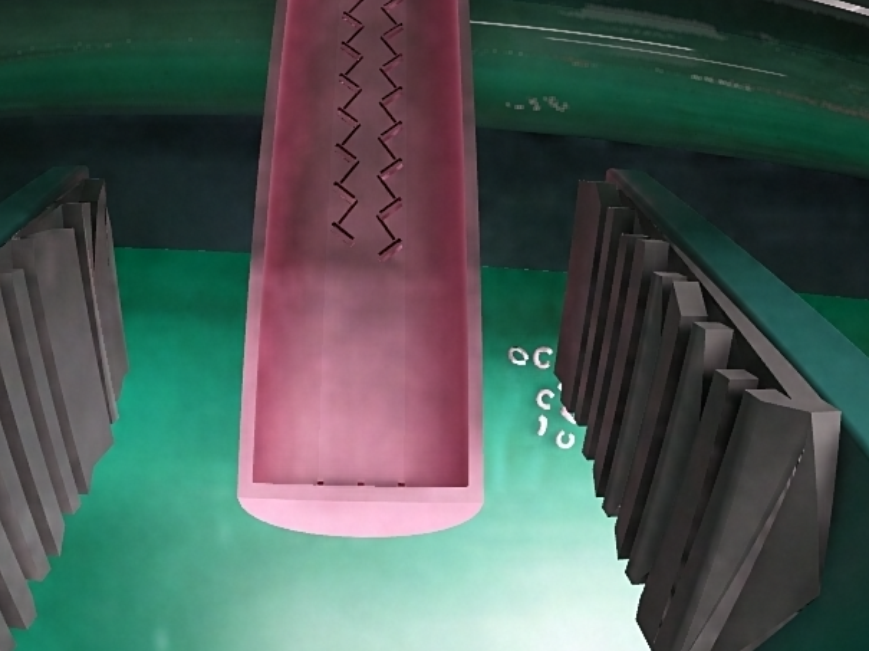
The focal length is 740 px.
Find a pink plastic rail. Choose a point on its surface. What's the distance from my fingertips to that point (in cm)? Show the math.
Where the fingertips would meet: pixel (344, 274), depth ≈ 7.7 cm
Pink plastic rail: pixel (407, 359), depth ≈ 9.4 cm
Ahead = object depth − fingertip depth = 9.4 − 7.7 = 1.7 cm
Right of the fingertips ≈ 0.7 cm
Down from the fingertips ≈ 1.0 cm
Total distance = √(ahead² + right² + down²) = √(1.7² + 0.7² + 1.0²) = 2.1 cm
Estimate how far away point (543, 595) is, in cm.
18.0
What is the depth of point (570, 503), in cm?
18.8
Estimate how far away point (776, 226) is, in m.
0.218
